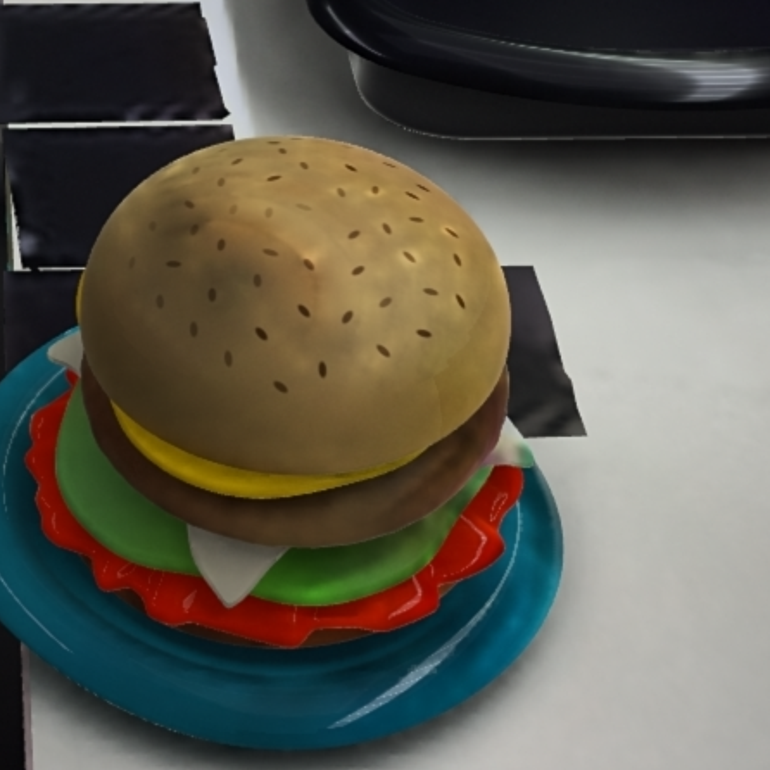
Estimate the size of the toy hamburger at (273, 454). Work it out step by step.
True size: about 7.9 cm
Edge pixels: (212, 640), (375, 152)
Size in pixels = sqrt((375 - 212)^2 + (640 - 152)^2) = 515 px
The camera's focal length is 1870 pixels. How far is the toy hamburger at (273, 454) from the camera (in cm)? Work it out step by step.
Depth = focal length * true size / size in pixels = 1870 * 7.9 / 515 = 28.7 cm
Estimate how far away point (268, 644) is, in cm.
29.0
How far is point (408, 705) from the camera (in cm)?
29.0
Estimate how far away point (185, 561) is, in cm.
28.6
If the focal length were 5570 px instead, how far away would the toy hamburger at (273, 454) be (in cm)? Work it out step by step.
Depth = focal length * true size / size in pixels = 5570 * 7.9 / 515 = 85.4 cm
